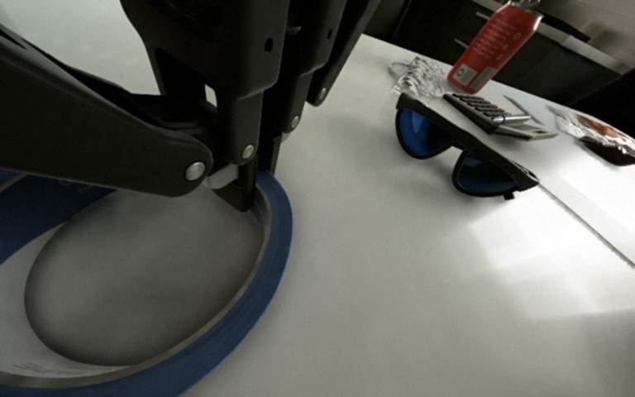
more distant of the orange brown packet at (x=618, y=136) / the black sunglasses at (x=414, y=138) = the orange brown packet
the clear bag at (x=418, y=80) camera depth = 287 millimeters
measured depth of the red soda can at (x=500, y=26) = 299 millimeters
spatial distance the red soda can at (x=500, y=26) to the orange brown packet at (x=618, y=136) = 616 millimeters
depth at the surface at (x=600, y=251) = 195 millimeters
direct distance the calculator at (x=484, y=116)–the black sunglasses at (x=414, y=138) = 198 millimeters
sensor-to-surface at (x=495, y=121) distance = 264 millimeters
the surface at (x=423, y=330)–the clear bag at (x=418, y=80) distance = 316 millimeters
